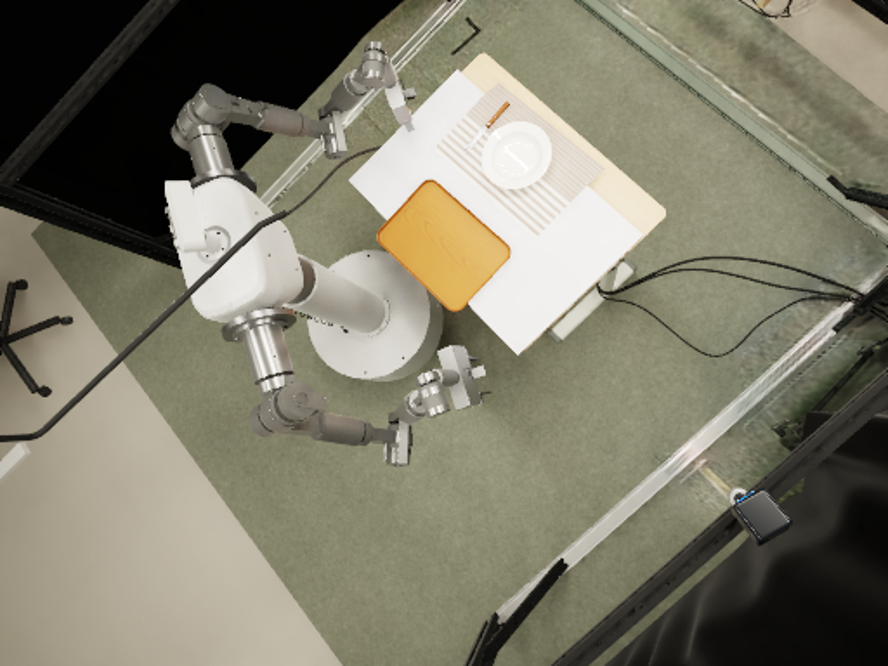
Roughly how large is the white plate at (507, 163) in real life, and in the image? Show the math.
Physical span: about 20.7 cm
Edge pixels: (482, 155), (551, 155)
Span in the image = 551 - 482 = 69 px
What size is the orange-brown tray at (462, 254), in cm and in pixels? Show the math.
Physical span: about 37.7 cm
Edge pixels: (401, 204), (485, 283)
Span in the image = sqrt((485 - 401)^2 + (283 - 204)^2) = 115 px
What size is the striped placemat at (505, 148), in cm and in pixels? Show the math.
Physical span: about 44.1 cm
Edge pixels: (466, 113), (568, 203)
Span in the image = sqrt((568 - 466)^2 + (203 - 113)^2) = 136 px
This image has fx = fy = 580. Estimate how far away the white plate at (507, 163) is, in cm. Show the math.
Distance from the camera = focal length * physical span / span in the image = 580 * 20.7 / 69 = 174.0 cm
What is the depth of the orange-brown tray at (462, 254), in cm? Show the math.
Distance from the camera = focal length * physical span / span in the image = 580 * 37.7 / 115 = 190.1 cm
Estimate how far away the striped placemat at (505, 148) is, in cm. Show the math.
Distance from the camera = focal length * physical span / span in the image = 580 * 44.1 / 136 = 188.1 cm
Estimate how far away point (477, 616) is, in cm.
229.2
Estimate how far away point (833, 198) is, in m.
2.160
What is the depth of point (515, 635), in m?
2.250
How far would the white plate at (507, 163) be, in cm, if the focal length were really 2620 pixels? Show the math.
Distance from the camera = focal length * physical span / span in the image = 2620 * 20.7 / 69 = 786.0 cm
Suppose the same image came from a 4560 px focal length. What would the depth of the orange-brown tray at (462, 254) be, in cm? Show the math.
Distance from the camera = focal length * physical span / span in the image = 4560 * 37.7 / 115 = 1494.9 cm
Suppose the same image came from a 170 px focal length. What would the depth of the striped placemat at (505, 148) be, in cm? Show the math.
Distance from the camera = focal length * physical span / span in the image = 170 * 44.1 / 136 = 55.1 cm
